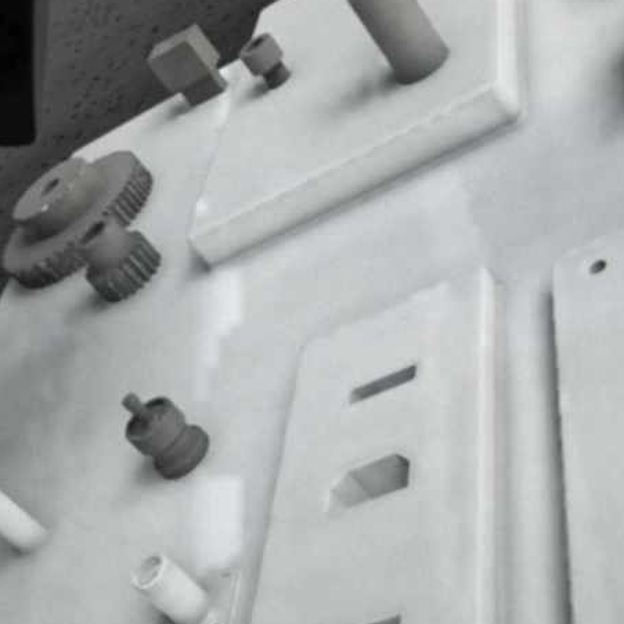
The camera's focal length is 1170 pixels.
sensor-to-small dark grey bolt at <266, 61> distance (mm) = 383
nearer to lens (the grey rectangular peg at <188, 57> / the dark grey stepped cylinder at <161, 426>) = dark grey stepped cylinder
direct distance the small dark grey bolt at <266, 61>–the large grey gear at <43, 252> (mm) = 106
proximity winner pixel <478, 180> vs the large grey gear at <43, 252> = pixel <478, 180>
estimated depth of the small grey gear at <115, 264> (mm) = 371
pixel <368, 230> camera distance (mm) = 315
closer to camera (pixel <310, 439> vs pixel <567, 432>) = pixel <567, 432>
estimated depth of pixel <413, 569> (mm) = 204
